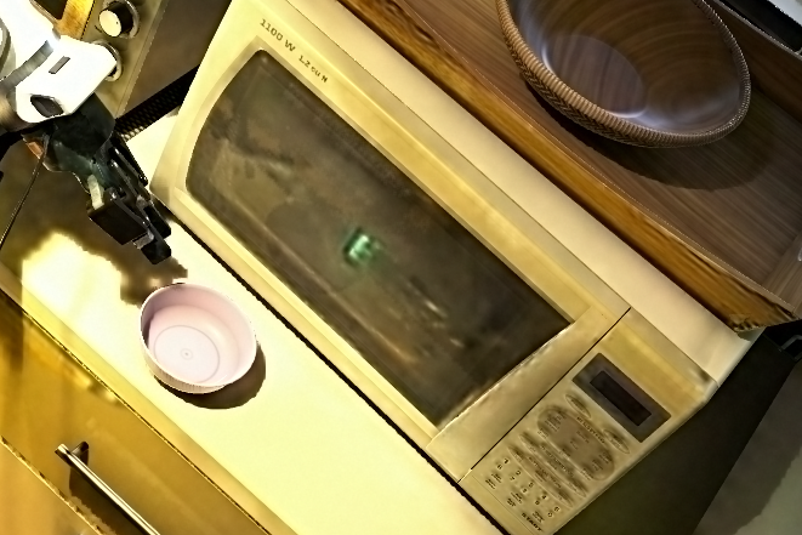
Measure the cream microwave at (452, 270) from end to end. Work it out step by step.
True size ≈ 51.3 cm
Endpoints: (205, 57), (656, 446)
Apparent size = sqrt((656 - 205)^2 + (446 - 57)^2) = 596 px
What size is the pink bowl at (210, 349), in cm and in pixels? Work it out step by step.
True size ≈ 11.0 cm
Endpoints: (139, 337), (256, 337)
Apparent size = 256 - 139 = 117 px
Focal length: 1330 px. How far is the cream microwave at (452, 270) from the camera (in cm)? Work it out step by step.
Depth = focal length * true size / apparent size = 1330 * 51.3 / 596 = 114.5 cm
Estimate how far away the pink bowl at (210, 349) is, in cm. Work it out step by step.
Depth = focal length * true size / apparent size = 1330 * 11.0 / 117 = 125.0 cm
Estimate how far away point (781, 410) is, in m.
1.435
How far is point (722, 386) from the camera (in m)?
1.499
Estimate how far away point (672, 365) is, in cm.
104.9
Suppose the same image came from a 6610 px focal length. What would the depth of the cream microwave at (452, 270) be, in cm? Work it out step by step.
Depth = focal length * true size / apparent size = 6610 * 51.3 / 596 = 568.9 cm
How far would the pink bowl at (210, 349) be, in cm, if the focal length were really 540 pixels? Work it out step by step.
Depth = focal length * true size / apparent size = 540 * 11.0 / 117 = 50.8 cm
